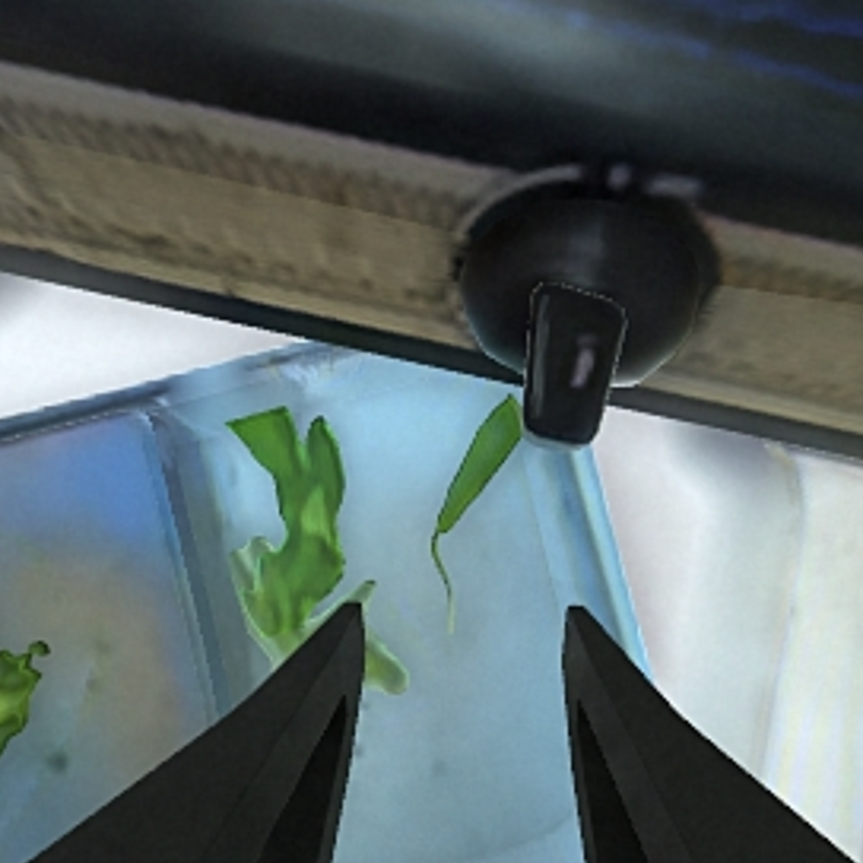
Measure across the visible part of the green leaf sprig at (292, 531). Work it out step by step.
Real size: about 7.1 cm
Edge pixels: (281, 406), (301, 627)
Size in the image = sqrt((301 - 281)^2 + (627 - 406)^2) = 222 px
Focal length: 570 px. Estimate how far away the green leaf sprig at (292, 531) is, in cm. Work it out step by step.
Distance from the camera = focal length * real size / size in the image = 570 * 7.1 / 222 = 18.2 cm
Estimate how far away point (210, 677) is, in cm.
16.1
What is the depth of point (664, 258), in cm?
10.5
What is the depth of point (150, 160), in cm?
11.6
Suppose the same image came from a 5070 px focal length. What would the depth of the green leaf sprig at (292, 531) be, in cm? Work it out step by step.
Distance from the camera = focal length * real size / size in the image = 5070 * 7.1 / 222 = 162.1 cm
